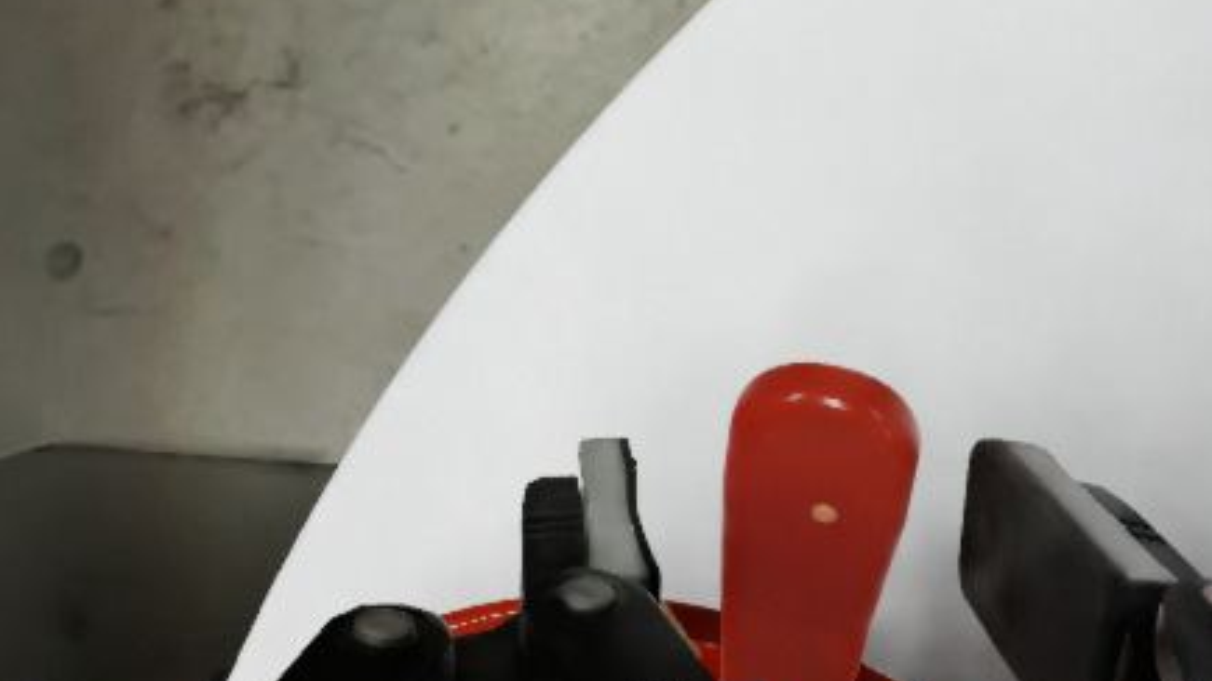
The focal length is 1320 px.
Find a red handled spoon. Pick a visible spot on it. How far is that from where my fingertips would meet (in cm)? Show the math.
Where the fingertips would meet: at (791, 509), depth ~ 16.6 cm
Red handled spoon: at (794, 509), depth ~ 15.3 cm
Forward = object depth - fingertip depth = 15.3 - 16.6 = -1.3 cm
Right of the fingertips ~ -0.3 cm
Down from the fingertips ~ -0.2 cm
Total distance = sqrt(forward**2 + right**2 + down**2) = sqrt((-1.3)**2 + (-0.3)**2 + (-0.2)**2) = 1.3 cm
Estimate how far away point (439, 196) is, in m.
0.993
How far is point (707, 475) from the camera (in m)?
0.243
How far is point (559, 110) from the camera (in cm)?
95.8
